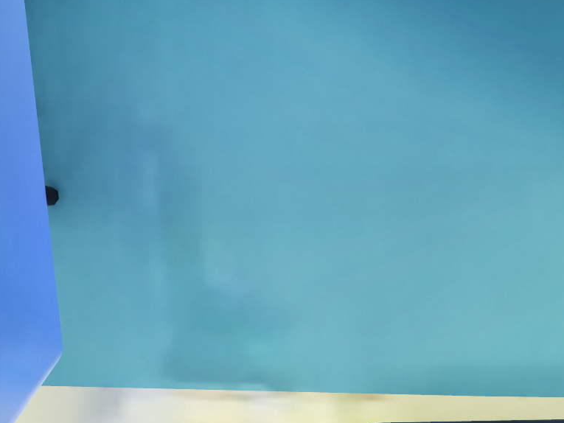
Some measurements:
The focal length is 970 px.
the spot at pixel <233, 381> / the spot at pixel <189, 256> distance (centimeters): 12.4
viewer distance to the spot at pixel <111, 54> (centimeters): 87.3
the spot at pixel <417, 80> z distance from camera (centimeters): 86.3
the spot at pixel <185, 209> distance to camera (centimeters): 89.2
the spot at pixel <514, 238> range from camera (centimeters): 88.1
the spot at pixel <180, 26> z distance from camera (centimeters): 86.6
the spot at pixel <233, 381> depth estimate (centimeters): 91.5
